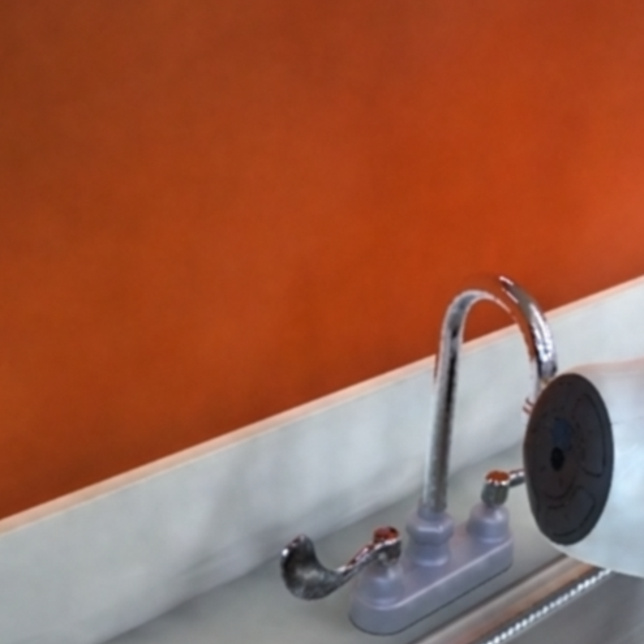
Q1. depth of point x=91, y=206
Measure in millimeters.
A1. about 665 millimeters

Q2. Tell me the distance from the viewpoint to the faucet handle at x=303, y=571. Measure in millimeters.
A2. about 681 millimeters

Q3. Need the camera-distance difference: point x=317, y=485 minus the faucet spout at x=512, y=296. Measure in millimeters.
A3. about 170 millimeters

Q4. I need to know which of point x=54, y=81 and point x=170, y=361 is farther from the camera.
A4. point x=170, y=361

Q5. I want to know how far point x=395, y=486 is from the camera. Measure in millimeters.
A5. about 899 millimeters

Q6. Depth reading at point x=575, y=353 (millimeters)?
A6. about 999 millimeters

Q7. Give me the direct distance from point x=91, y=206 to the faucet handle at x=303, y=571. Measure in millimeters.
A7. about 229 millimeters

